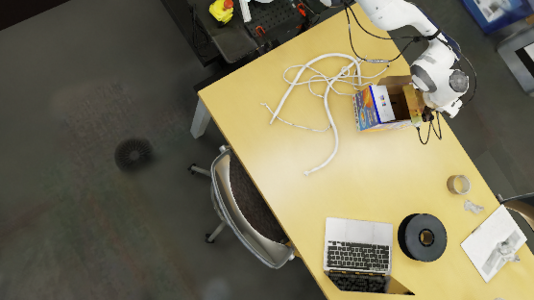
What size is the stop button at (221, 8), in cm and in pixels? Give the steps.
Physical span ≈ 9.8 cm
Opposite edges: (214, 1), (231, 19)
Span in pixels = √((231 - 214)² + (19 - 1)²) = 25 px
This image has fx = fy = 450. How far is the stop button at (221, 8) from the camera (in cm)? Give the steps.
Depth = focal length · physical span / span in pixels = 450 · 9.8 / 25 = 176.4 cm
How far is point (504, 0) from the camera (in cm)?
314.2
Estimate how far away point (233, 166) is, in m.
2.047
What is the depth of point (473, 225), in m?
2.032
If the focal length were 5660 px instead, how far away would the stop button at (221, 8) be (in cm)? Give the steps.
Depth = focal length · physical span / span in pixels = 5660 · 9.8 / 25 = 2218.7 cm
